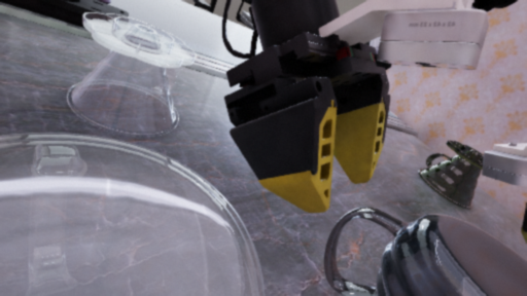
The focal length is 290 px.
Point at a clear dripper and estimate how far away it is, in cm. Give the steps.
Location: (131, 93)
Edge pixels: (112, 132), (143, 21)
Size in the image = sqrt((143 - 112)^2 + (132 - 21)^2) = 115 px
Real size ≈ 10.7 cm
Depth = focal length * real size / size in the image = 290 * 10.7 / 115 = 27.0 cm
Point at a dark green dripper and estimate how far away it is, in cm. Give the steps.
Location: (459, 187)
Edge pixels: (427, 158), (477, 183)
Size in the image = sqrt((477 - 427)^2 + (183 - 158)^2) = 56 px
Real size ≈ 10.4 cm
Depth = focal length * real size / size in the image = 290 * 10.4 / 56 = 53.9 cm
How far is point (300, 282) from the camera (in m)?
0.213
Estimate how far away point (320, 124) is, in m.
0.143
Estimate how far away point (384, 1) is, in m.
0.139
